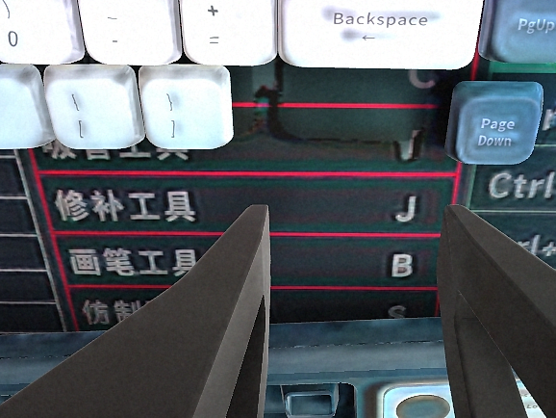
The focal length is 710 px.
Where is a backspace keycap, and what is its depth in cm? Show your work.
Position in the image: (395, 35)
Edges: (278, 18), (479, 22)
Apparent size = sqrt((479 - 278)^2 + (22 - 18)^2) = 201 px
Actual size: about 3.5 cm
Distance = focal length * actual size / apparent size = 710 * 3.5 / 201 = 12.4 cm
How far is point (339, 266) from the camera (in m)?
0.17
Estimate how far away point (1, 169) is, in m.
0.16
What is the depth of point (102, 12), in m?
0.12
